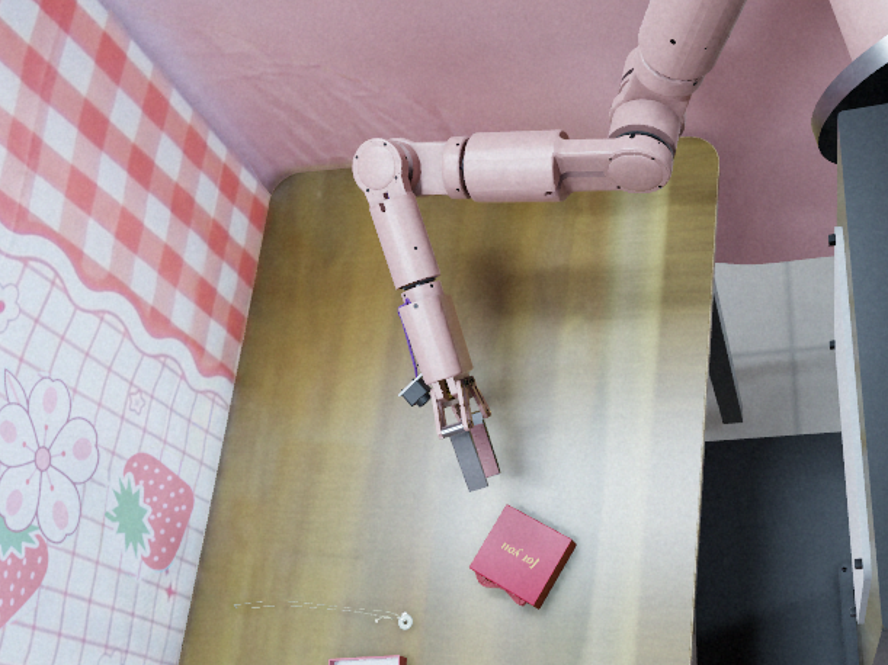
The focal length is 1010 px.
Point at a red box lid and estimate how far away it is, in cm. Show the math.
Position in the image: (528, 562)
Endpoints: (485, 538), (556, 579)
Span in the image = √((556 − 485)² + (579 − 538)²) = 82 px
True span ≈ 8.9 cm
Distance = focal length × true span ÷ span in the image = 1010 × 8.9 ÷ 82 = 109.6 cm
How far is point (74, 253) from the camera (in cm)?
99.7
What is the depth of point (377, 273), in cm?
128.0
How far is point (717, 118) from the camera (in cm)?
116.7
